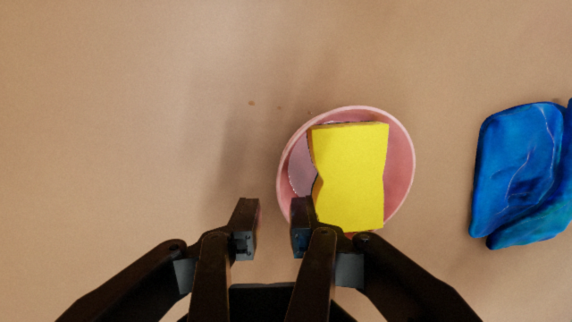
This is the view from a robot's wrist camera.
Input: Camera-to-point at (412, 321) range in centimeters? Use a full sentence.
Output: From the lens, the point at (412, 321) is about 7.5 cm away.
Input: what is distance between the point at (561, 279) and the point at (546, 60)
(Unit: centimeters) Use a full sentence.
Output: The direct distance between the point at (561, 279) and the point at (546, 60) works out to 43.2 cm.
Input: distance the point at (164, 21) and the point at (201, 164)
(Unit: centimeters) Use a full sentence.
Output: Measured in 3D, the distance from the point at (164, 21) to the point at (201, 164) is 12.9 cm.
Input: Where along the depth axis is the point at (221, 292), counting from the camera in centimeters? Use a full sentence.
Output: The distance between the camera and the point at (221, 292) comes out to 7.5 cm.
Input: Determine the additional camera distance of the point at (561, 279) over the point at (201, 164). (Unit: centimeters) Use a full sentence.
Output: Seen from the camera, the point at (561, 279) lies further off than the point at (201, 164) by about 19.5 cm.
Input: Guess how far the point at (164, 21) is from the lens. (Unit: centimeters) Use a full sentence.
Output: The point at (164, 21) appears at a camera distance of 18.9 cm.
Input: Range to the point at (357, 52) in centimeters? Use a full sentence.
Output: In camera coordinates, the point at (357, 52) has a depth of 22.8 cm.
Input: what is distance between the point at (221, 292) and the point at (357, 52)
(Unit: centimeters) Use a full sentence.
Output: Between the point at (221, 292) and the point at (357, 52), the distance is 23.7 cm.
